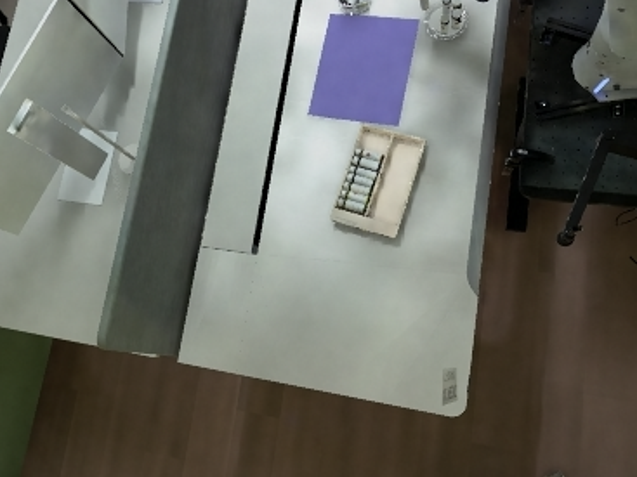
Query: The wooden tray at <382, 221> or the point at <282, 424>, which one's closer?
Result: wooden tray at <382, 221>
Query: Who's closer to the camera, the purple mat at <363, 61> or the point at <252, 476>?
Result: purple mat at <363, 61>
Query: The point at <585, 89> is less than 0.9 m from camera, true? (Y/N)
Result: N.
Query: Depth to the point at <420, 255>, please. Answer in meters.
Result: 1.8
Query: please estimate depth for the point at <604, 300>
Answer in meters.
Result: 2.4
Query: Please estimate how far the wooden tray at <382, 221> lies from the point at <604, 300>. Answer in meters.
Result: 1.0
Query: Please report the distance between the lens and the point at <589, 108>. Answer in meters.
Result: 1.8
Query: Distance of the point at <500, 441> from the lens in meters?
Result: 2.4
